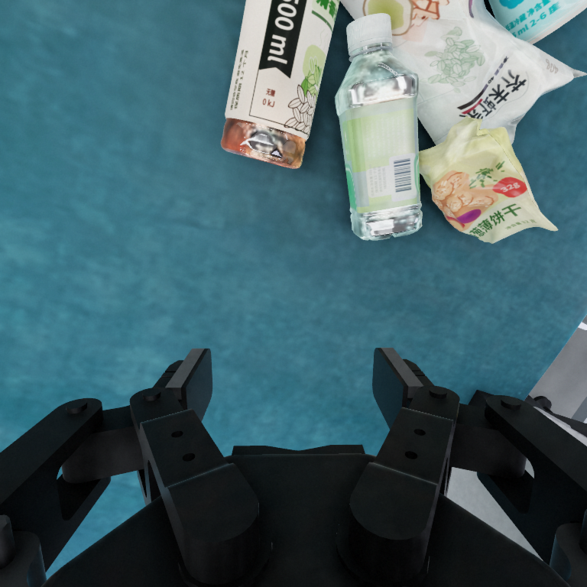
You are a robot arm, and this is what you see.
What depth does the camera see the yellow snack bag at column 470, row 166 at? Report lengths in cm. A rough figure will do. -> 27 centimetres
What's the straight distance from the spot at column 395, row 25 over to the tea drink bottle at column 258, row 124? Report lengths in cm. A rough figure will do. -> 13 centimetres
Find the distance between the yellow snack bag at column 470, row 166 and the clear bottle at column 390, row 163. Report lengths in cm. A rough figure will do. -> 6 centimetres
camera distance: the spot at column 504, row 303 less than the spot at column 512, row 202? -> no
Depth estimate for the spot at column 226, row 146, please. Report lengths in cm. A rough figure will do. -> 28 centimetres
